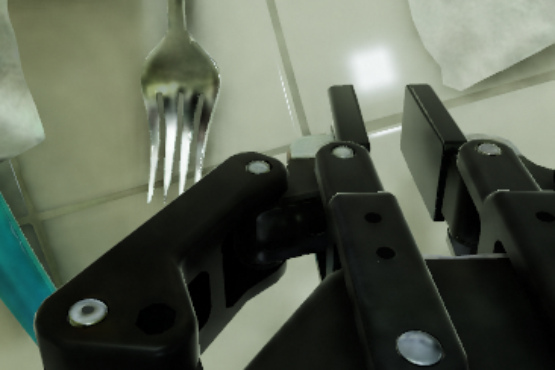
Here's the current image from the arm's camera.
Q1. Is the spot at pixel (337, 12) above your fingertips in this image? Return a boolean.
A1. true

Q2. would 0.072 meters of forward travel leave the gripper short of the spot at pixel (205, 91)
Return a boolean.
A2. false

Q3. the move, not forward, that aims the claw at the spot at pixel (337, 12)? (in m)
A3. left 0.007 / up 0.015

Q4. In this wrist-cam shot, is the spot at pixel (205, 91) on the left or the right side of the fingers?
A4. left

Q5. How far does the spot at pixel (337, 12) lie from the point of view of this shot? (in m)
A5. 0.214

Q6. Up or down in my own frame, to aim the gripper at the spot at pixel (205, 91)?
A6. down

